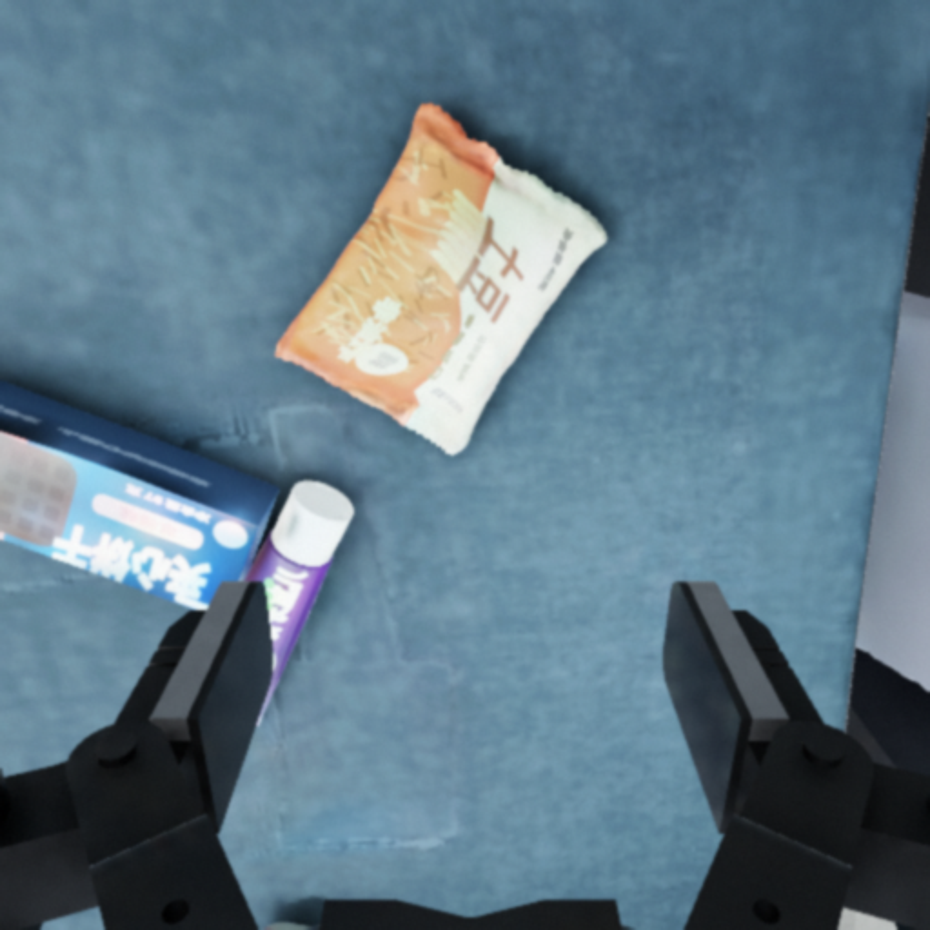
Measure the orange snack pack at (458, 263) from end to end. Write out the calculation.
Physical span ≈ 12.4 cm
Opposite edges: (373, 406), (515, 169)
Apparent span = √((515 − 373)² + (406 − 169)²) = 276 px
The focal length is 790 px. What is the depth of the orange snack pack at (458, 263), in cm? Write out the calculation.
Depth = focal length × physical span / apparent span = 790 × 12.4 / 276 = 35.5 cm
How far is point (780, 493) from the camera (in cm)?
41.7
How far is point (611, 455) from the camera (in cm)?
40.8
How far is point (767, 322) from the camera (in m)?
0.385
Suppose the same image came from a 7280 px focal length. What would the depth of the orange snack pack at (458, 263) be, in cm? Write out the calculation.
Depth = focal length × physical span / apparent span = 7280 × 12.4 / 276 = 327.1 cm
